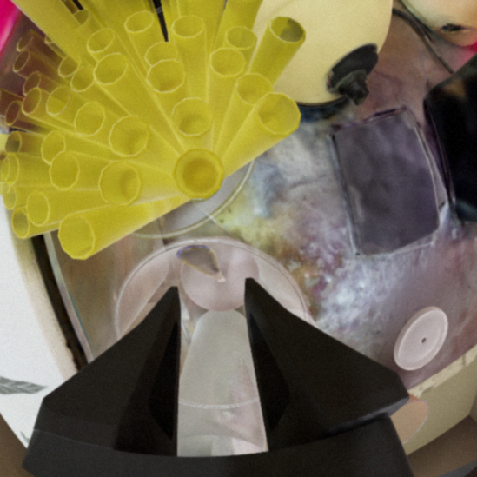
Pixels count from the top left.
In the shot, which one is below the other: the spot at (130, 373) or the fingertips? the spot at (130, 373)
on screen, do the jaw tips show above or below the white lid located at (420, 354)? above
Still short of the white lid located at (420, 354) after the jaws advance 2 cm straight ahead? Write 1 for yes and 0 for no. 1
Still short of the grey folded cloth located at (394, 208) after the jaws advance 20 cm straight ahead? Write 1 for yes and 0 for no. 0
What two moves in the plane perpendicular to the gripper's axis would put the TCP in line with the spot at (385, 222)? 19.4 cm right, 4.0 cm down
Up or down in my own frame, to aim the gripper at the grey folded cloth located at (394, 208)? down
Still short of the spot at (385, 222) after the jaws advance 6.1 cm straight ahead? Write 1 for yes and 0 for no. 1
